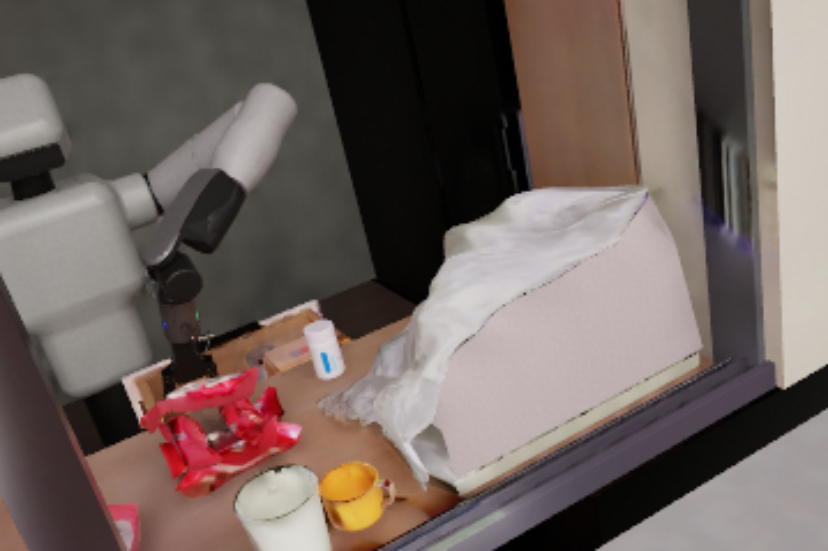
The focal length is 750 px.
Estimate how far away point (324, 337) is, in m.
1.13
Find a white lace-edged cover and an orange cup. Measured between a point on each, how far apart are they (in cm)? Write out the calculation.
White lace-edged cover: at (531, 346), depth ≈ 81.5 cm
Orange cup: at (358, 489), depth ≈ 87.3 cm
Gap in the image plane ≈ 25.6 cm
Depth gap = 87.3 - 81.5 = 5.8 cm
Distance = √(gap in the image plane² + depth gap²) = √(25.6² + 5.8²) = 26.2 cm
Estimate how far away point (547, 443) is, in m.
0.87
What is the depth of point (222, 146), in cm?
119.8
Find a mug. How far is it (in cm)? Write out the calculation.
Location: (296, 515)
Edges: (253, 544), (322, 509)
Size in the image = √((322 - 253)² + (544 - 509)²) = 77 px
Actual size ≈ 7.4 cm
Depth = focal length · actual size / size in the image = 750 · 7.4 / 77 = 72.1 cm
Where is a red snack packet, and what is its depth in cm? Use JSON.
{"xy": [252, 434], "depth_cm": 94.8}
